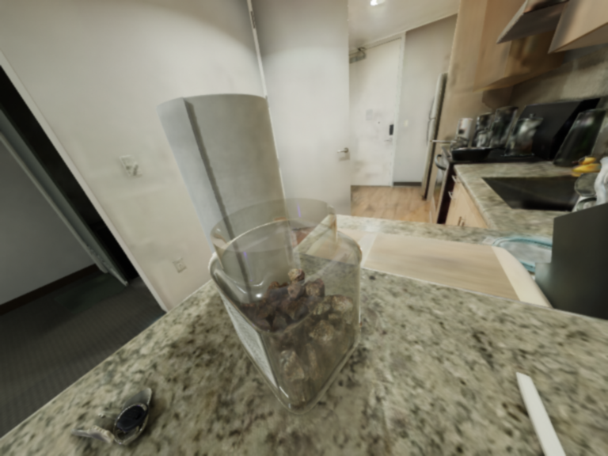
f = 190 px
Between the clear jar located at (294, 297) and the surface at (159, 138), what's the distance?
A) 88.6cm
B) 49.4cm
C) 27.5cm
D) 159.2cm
D) 159.2cm
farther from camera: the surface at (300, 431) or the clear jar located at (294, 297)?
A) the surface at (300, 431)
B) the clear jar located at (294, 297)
A) the surface at (300, 431)
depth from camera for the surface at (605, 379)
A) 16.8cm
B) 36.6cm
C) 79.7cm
A) 16.8cm
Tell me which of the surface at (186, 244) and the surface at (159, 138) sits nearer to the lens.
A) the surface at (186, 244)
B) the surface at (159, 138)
B) the surface at (159, 138)
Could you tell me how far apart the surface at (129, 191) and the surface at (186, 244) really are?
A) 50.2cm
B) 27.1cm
A) 50.2cm
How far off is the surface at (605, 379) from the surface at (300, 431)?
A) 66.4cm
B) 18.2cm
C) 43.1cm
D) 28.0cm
D) 28.0cm
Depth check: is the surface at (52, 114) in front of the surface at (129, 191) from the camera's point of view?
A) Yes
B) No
A) Yes
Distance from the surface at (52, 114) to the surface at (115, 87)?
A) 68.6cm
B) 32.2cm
B) 32.2cm
